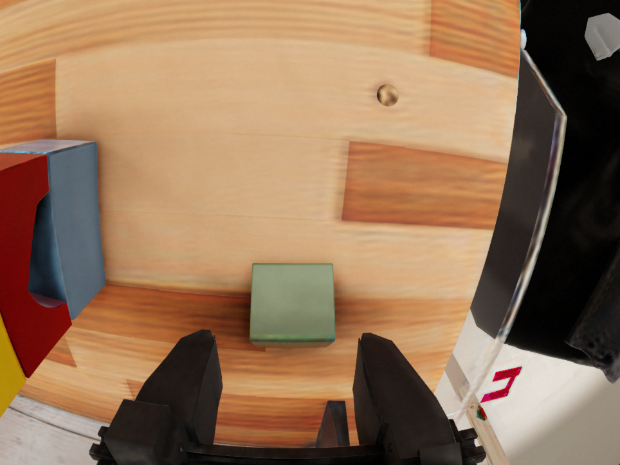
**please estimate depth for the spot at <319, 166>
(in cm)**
Approx. 10.8 centimeters

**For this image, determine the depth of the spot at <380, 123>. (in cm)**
Approx. 10.3 centimeters

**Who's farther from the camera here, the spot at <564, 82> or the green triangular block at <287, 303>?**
The spot at <564, 82>

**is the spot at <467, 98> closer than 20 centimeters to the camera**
Yep

